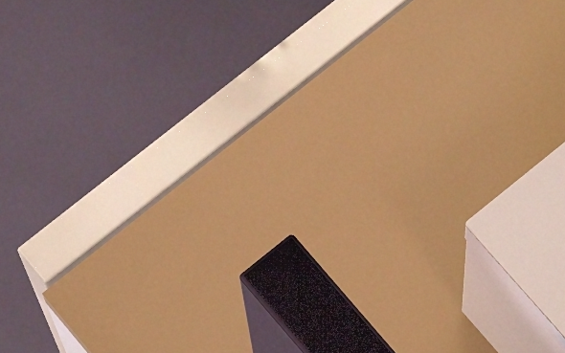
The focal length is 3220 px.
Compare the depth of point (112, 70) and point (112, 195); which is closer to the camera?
Point (112, 195)
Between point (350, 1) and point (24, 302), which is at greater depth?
Point (24, 302)
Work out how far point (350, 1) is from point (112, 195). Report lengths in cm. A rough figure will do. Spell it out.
Ten centimetres
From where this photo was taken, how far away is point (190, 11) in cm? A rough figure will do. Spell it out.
One hundred fifty-five centimetres
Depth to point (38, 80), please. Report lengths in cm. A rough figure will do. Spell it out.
One hundred fifty-four centimetres
